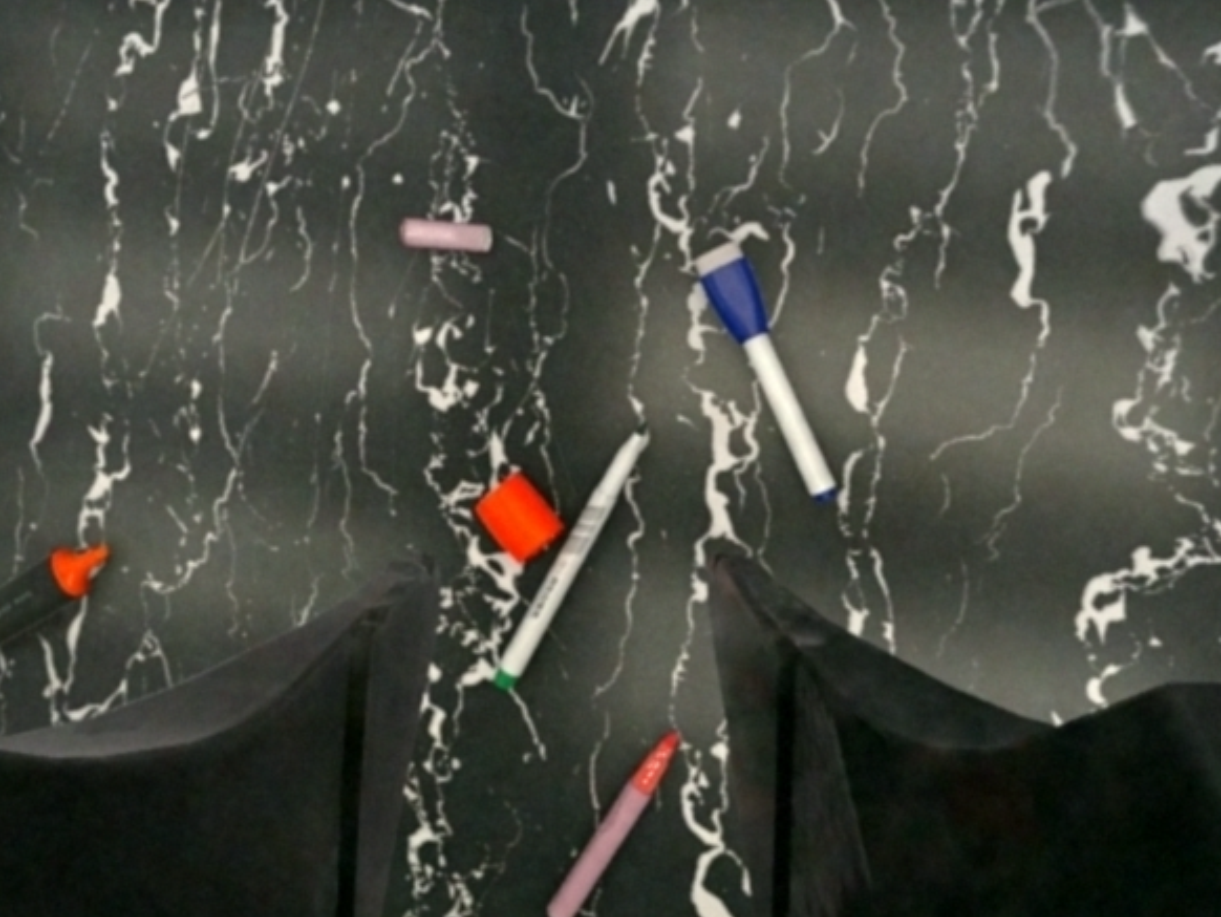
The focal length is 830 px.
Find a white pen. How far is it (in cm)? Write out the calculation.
Pixel: (557, 590)
Edges: (500, 685), (645, 422)
Span in the image = √((645 - 500)² + (685 - 422)²) = 300 px
Actual span ≈ 13.4 cm
Depth = focal length × actual span / span in the image = 830 × 13.4 / 300 = 37.1 cm
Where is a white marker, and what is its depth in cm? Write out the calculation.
Pixel: (762, 361)
Edges: (754, 337), (827, 499)
Span in the image = √((827 - 754)² + (499 - 337)²) = 178 px
Actual span ≈ 7.2 cm
Depth = focal length × actual span / span in the image = 830 × 7.2 / 178 = 33.6 cm
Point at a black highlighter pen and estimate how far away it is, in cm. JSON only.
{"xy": [13, 620], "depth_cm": 42.5}
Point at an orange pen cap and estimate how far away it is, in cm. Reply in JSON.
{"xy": [536, 521], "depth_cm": 35.9}
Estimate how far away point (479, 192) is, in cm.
37.7
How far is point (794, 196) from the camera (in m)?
0.346
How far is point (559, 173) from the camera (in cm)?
36.9
